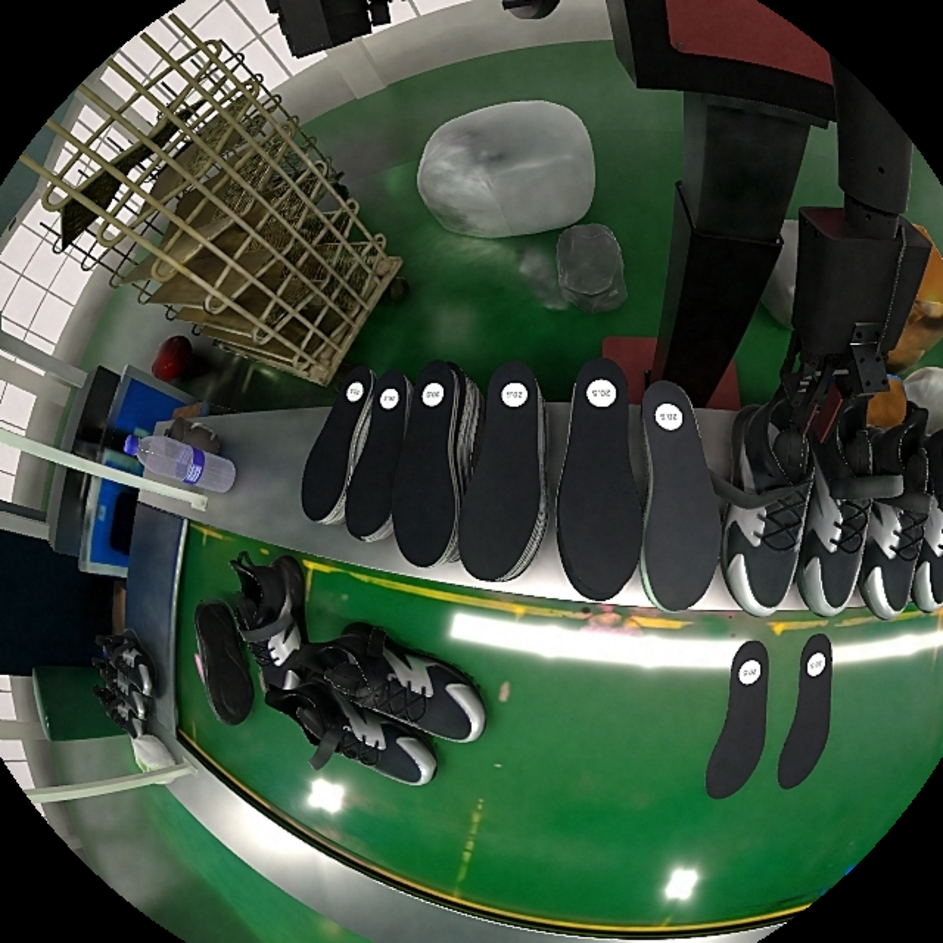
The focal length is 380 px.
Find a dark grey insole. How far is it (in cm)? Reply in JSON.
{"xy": [607, 529], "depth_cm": 31.9}
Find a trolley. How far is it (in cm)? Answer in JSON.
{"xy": [291, 310], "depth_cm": 108.0}
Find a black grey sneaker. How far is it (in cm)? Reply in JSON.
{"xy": [761, 575], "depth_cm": 29.0}
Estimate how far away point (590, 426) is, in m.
0.35
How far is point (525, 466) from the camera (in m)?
0.38
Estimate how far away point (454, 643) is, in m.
0.45
